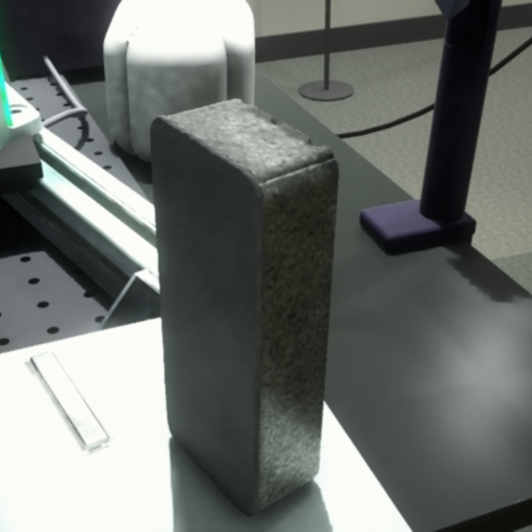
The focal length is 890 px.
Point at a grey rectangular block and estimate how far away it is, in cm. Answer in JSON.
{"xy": [228, 201], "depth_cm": 23.4}
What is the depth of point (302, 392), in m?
0.274
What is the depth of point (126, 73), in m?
0.613
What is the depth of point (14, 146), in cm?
53.2
